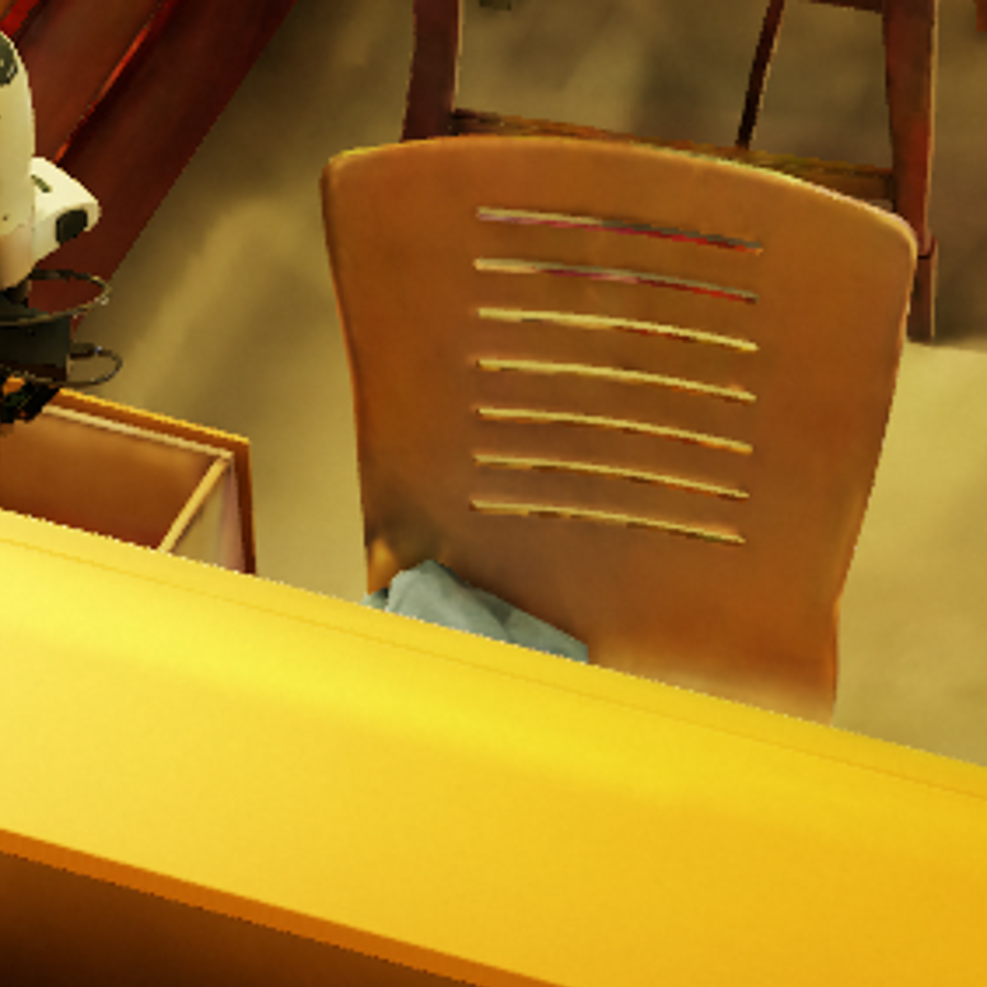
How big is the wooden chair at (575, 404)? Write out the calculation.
Real span ≈ 40.3 cm
Edges: (346, 362), (878, 461)
Span in the image = sqrt((878 - 346)^2 + (461 - 362)^2) = 541 px
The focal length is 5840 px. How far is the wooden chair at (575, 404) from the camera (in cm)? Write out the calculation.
Distance = focal length * real span / span in the image = 5840 * 40.3 / 541 = 435.0 cm
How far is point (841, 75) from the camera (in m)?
5.584
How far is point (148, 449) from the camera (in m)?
4.175
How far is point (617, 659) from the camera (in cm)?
441.4
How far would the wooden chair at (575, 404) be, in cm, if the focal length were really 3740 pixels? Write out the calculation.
Distance = focal length * real span / span in the image = 3740 * 40.3 / 541 = 278.6 cm
